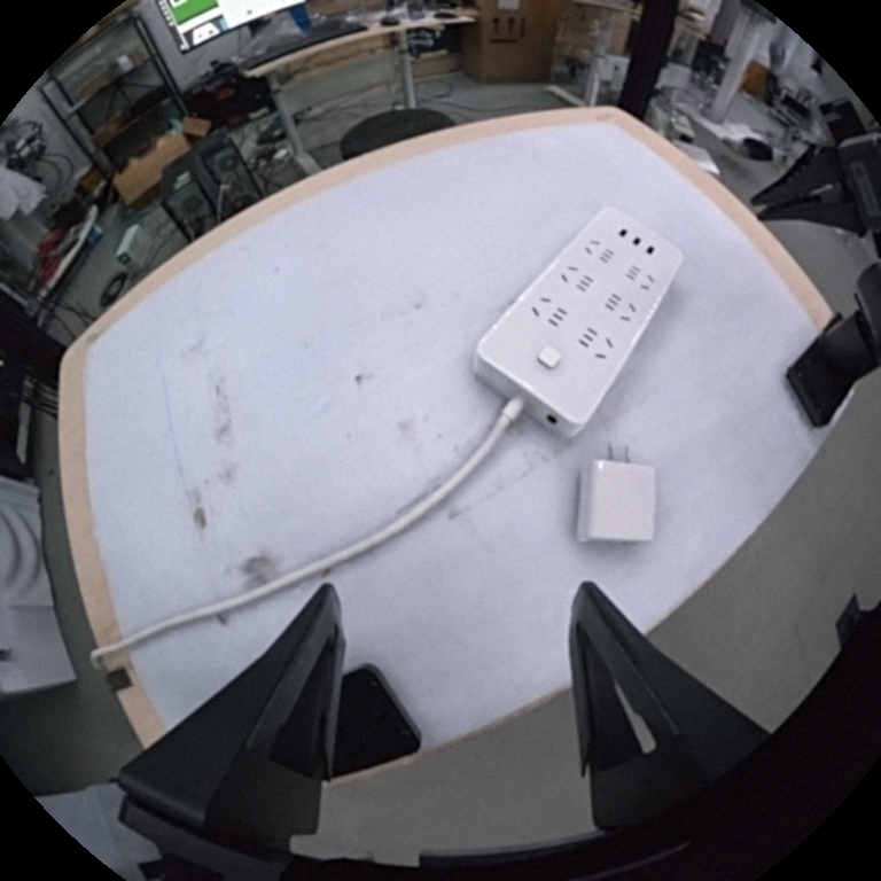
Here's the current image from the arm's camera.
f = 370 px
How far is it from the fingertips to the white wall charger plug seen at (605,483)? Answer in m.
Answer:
0.141
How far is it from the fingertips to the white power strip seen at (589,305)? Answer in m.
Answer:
0.223
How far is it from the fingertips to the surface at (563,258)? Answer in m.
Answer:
0.257
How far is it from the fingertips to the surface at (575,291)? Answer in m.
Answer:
0.229
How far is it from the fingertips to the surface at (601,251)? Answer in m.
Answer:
0.281
